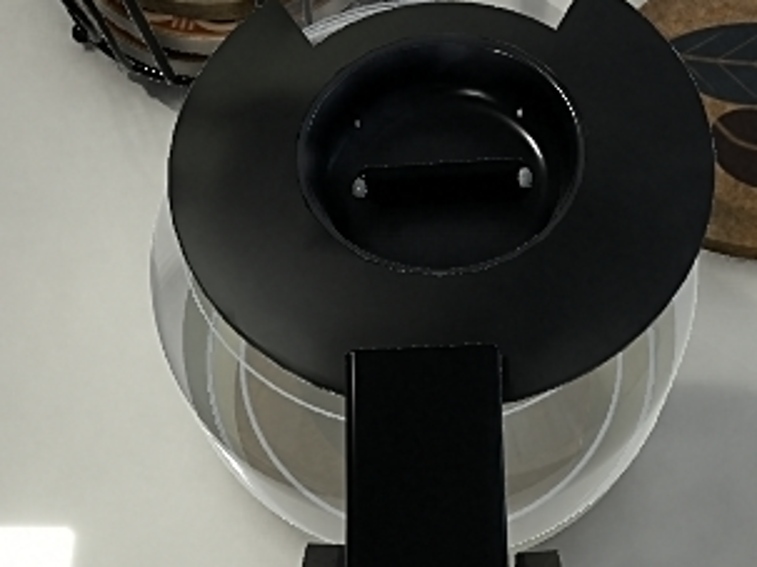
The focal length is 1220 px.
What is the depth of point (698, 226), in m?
0.212
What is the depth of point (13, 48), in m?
0.387
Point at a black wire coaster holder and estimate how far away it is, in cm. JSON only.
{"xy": [83, 33], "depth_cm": 37.8}
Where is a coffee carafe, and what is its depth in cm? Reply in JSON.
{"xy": [388, 310], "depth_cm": 20.4}
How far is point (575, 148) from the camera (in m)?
0.217
